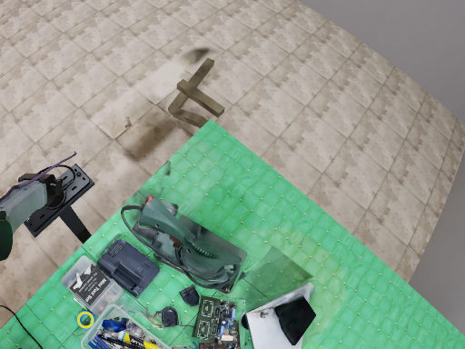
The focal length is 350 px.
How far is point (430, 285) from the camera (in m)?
1.305
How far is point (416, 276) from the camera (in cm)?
151.3
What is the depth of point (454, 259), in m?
1.258
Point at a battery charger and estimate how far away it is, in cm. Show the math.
Position in the image: (138, 276)
Edges: (108, 249), (150, 284)
Apparent span = sqrt((150 - 108)^2 + (284 - 249)^2) = 55 px
Actual span: about 12.4 cm
Depth = focal length * actual span / apparent span = 350 * 12.4 / 55 = 78.9 cm
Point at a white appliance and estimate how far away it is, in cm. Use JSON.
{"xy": [287, 320], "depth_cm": 69.1}
